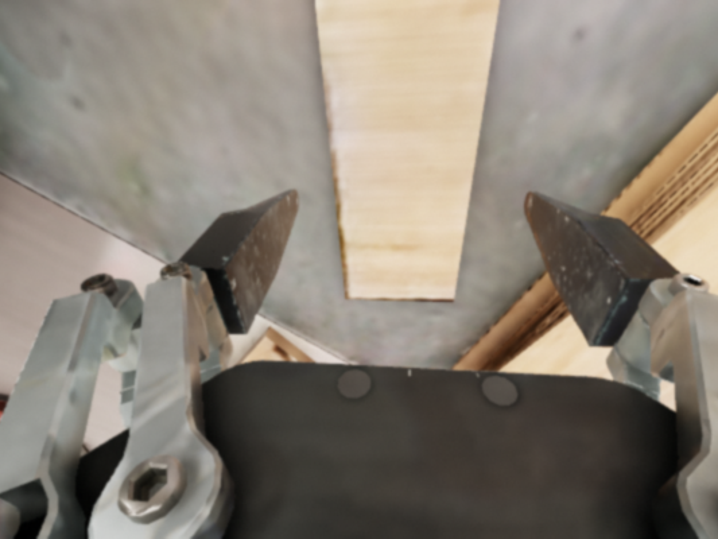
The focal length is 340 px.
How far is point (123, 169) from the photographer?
168 mm

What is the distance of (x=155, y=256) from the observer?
198 millimetres

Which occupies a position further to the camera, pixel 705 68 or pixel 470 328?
pixel 470 328

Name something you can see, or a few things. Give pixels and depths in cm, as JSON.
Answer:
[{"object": "wood offcut strip", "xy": [402, 169], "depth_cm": 15.1}]

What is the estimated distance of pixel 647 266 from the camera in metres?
0.069

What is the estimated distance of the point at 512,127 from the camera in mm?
139

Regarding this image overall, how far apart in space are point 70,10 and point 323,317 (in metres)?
0.173

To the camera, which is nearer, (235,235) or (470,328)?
(235,235)

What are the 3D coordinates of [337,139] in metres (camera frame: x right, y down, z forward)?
(-0.009, -0.055, 0.146)

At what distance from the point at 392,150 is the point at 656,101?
0.104m

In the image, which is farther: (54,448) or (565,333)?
(565,333)

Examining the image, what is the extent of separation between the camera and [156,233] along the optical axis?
7.43 inches

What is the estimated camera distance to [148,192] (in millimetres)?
174

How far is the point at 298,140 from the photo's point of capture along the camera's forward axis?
0.152m

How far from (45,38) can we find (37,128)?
1.63 inches

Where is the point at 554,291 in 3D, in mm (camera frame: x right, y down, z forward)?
(107, 12, 182)

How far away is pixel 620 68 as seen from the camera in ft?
0.405

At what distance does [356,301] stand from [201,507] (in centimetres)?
17.4
